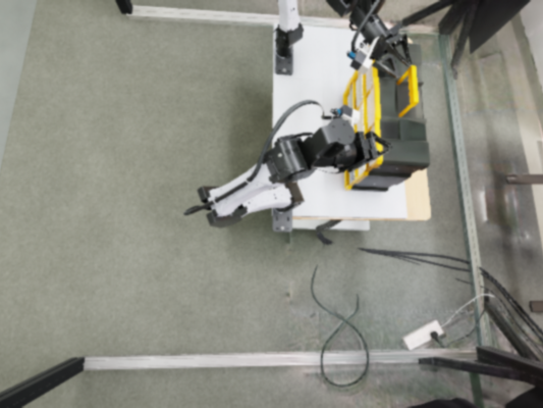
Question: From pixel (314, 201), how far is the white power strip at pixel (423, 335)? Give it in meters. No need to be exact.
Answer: Best guess: 1.1 m.

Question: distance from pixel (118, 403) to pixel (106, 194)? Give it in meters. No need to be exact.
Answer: Approximately 1.0 m.

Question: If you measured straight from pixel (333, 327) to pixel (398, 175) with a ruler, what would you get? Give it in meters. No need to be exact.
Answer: Just about 1.0 m.

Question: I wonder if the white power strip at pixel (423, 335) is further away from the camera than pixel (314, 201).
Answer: Yes

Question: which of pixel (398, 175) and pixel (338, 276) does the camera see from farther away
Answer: Pixel (338, 276) is deeper.

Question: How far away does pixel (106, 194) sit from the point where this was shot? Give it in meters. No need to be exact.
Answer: Maybe 1.7 m.

